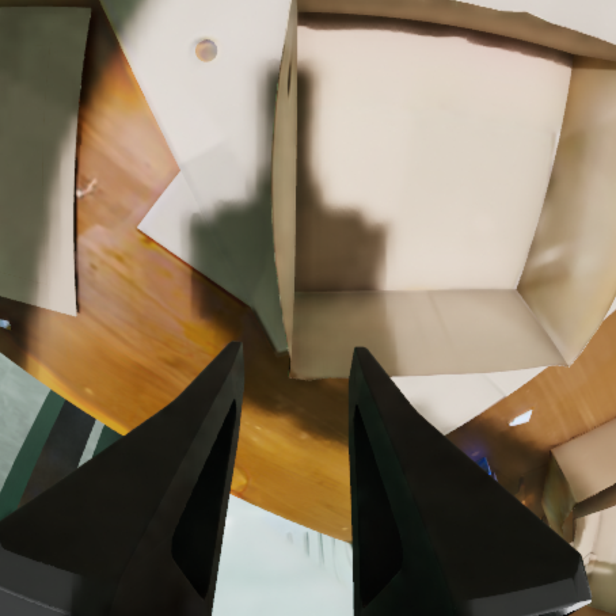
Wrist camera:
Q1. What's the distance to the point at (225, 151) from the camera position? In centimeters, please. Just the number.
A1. 19.4

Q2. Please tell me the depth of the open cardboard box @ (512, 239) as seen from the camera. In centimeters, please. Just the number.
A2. 22.3

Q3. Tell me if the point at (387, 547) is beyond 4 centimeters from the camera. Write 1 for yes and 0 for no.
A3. 1

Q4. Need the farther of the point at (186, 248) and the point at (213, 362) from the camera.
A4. point at (186, 248)

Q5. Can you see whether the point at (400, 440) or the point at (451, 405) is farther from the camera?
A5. point at (451, 405)

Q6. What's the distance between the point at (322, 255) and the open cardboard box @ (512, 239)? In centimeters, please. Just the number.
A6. 11.4

